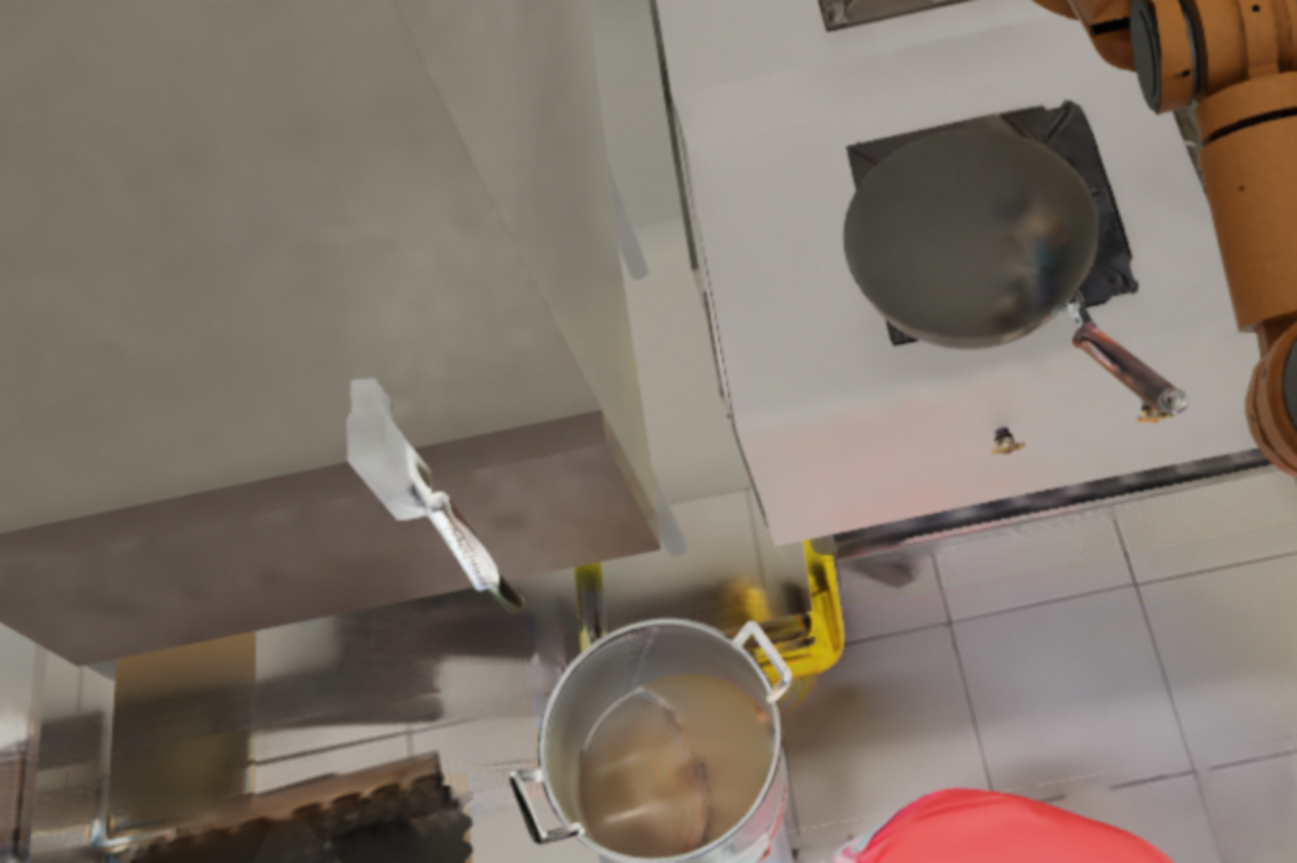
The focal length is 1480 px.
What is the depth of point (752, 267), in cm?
182.4
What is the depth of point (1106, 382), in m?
1.74
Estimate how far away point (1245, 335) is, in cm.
169.9
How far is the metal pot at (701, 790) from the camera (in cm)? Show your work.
True size ~ 30.9 cm
Opposite edges: (538, 750), (785, 759)
Apparent size = sqrt((785 - 538)**2 + (759 - 750)**2) = 247 px
Depth = focal length * true size / apparent size = 1480 * 30.9 / 247 = 185.1 cm
